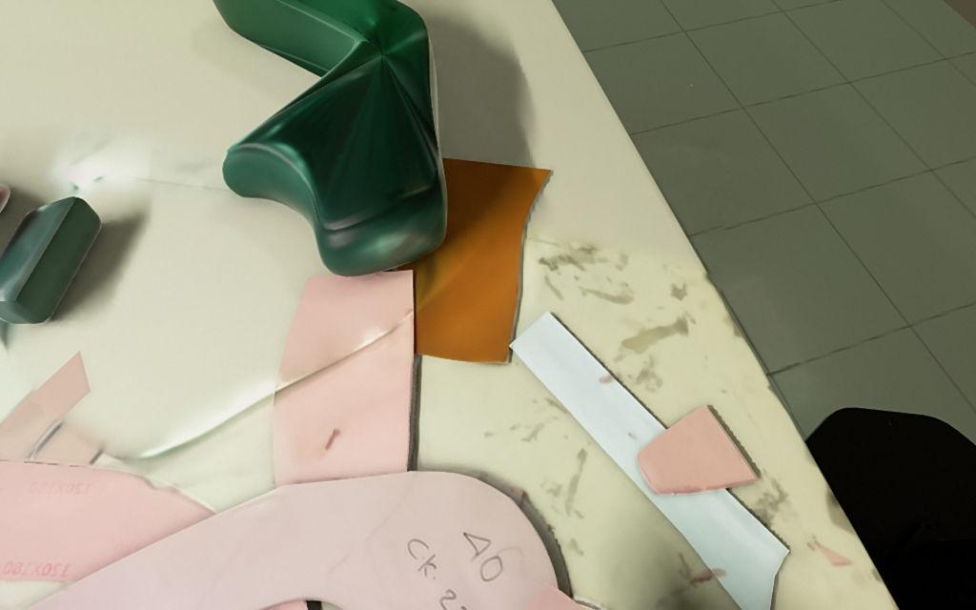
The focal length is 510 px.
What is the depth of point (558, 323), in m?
0.329
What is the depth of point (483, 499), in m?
0.273
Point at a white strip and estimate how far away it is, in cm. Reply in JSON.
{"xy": [605, 414], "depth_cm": 30.1}
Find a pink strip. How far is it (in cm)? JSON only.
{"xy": [337, 359], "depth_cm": 31.3}
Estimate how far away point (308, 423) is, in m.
0.294
